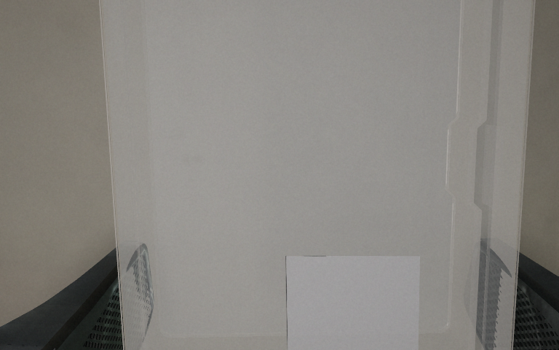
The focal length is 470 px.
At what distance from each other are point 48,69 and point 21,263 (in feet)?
0.214

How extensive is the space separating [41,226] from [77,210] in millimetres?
14

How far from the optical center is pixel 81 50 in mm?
149

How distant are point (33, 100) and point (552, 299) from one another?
0.502 feet

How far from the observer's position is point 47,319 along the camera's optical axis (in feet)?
0.295

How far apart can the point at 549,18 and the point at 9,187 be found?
7.11 inches

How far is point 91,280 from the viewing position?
10.5cm

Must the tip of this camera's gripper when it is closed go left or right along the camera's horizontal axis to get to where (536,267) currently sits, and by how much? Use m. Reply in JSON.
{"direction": "right", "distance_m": 0.051}

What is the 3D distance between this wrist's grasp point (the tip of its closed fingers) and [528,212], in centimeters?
7.9

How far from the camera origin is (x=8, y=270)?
16.0 centimetres

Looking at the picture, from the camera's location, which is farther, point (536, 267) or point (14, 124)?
point (14, 124)

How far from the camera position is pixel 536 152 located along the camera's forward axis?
0.154 m

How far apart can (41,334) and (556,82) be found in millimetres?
157

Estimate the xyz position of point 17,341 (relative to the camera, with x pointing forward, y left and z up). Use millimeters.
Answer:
(82, 45, -29)

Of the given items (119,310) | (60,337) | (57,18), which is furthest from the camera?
(57,18)

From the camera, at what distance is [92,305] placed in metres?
0.096

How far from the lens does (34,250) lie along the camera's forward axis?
6.25 inches

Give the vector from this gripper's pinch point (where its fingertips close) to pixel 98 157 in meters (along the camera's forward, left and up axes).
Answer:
(0.021, 0.068, 0.034)

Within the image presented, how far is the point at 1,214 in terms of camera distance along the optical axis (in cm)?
15.7

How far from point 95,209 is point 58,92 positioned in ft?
0.128

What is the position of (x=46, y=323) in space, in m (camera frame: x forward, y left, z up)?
(0.088, 0.043, -0.028)

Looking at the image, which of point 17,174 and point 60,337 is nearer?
point 60,337

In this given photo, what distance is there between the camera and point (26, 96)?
151 millimetres

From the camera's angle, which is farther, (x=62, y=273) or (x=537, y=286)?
(x=62, y=273)

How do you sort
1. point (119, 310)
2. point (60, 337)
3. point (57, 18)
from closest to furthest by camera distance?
point (60, 337) → point (119, 310) → point (57, 18)

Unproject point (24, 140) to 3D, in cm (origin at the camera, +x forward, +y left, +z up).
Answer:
(15.3, 8.2, 1.1)

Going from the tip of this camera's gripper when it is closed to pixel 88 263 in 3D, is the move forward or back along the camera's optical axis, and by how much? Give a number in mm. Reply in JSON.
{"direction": "forward", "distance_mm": 26}
